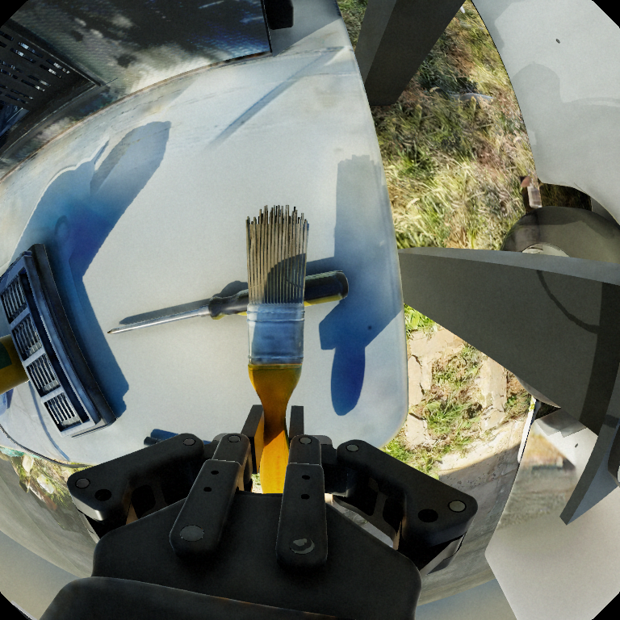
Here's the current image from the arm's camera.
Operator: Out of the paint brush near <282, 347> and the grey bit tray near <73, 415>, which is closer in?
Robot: The paint brush.
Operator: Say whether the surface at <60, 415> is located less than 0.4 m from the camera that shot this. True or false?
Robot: True.
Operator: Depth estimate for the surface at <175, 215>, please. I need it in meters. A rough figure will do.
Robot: Approximately 0.17 m.
